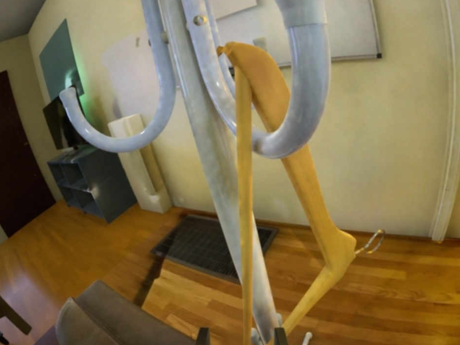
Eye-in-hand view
Q: I need to know whether the white coat rack near x=192, y=63 is less than 30 cm from the hand's fingertips.
A: Yes.
Q: Teleop check — nudging the hand 20 cm forward, would it still be short of pixel x=122, y=332?
A: No.
Q: State whether pixel x=122, y=332 appears left or right of the gripper. Use a full sentence.
A: Pixel x=122, y=332 lies to the gripper's left.
Q: Lining up with pixel x=210, y=107 — what's the left/right and up/down move for the gripper? Use a full sentence.
A: The in-plane displacement between the gripper axis and pixel x=210, y=107 amounts to 2.7 cm to the left and 17.8 cm up.
Q: wrist view, fingers at pixel x=122, y=332, up or down? Use a full sentence.
A: From the wrist cam's viewpoint, getting the tool on pixel x=122, y=332 means going down.
